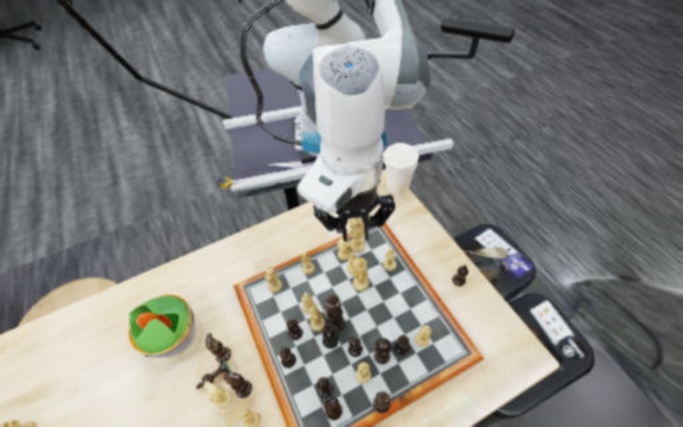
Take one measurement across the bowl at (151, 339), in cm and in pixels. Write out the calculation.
Physical size: about 11.4 cm
Opposite edges: (132, 337), (187, 309)
Apparent size = sqrt((187 - 132)^2 + (337 - 309)^2) = 62 px
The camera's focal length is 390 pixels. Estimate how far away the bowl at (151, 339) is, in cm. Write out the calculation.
Depth = focal length * physical size / apparent size = 390 * 11.4 / 62 = 71.7 cm
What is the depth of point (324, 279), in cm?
83.7
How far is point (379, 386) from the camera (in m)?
0.703
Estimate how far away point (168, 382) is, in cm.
74.2
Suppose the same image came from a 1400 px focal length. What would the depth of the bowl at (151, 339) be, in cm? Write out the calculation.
Depth = focal length * physical size / apparent size = 1400 * 11.4 / 62 = 257.4 cm
